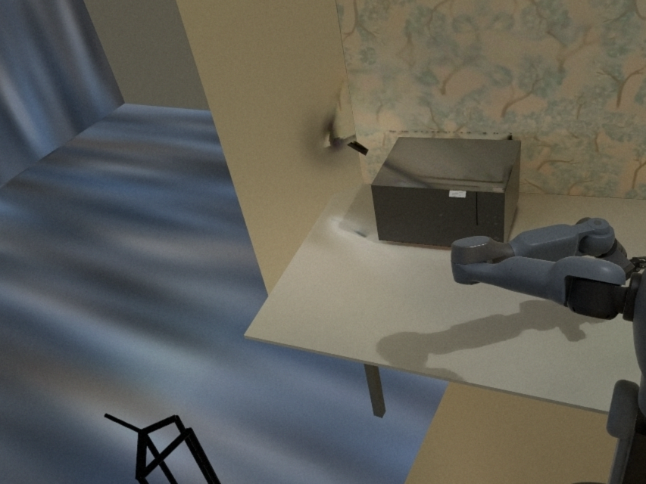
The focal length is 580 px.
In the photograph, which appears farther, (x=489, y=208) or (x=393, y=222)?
(x=393, y=222)

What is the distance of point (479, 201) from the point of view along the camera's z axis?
2045 mm

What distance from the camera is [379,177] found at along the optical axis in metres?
2.200

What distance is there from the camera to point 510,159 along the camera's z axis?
2143 millimetres

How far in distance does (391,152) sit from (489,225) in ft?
1.626

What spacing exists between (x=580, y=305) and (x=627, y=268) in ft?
1.366

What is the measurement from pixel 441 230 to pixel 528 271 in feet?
2.710

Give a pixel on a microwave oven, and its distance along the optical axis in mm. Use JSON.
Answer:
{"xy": [417, 177], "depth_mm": 2155}

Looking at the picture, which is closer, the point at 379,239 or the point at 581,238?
the point at 581,238

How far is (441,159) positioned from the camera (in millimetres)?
2220

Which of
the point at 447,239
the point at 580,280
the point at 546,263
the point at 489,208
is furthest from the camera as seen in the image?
the point at 447,239

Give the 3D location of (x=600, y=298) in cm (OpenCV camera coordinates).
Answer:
(57.7, 11.7, 122.7)

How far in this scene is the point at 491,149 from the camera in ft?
7.275

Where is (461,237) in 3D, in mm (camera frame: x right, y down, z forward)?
(514, -18, 2171)

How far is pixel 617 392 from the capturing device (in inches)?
55.79

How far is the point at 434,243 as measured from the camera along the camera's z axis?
2236 mm

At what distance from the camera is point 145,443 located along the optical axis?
1911 millimetres

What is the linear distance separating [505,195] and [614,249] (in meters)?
0.477
